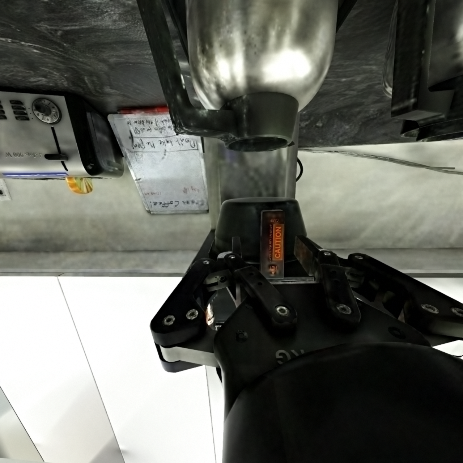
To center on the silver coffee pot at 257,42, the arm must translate left.
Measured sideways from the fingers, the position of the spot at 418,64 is 140 millimeters right.
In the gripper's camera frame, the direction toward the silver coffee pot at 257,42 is up.
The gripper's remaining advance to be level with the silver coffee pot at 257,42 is 34 millimeters.
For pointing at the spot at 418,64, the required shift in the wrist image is up.
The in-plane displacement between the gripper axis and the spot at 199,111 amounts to 67 millimeters left and 123 millimeters up.
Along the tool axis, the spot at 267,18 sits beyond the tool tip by 30 millimeters.
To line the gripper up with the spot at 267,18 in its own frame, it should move 7 millimeters left and 181 millimeters up.
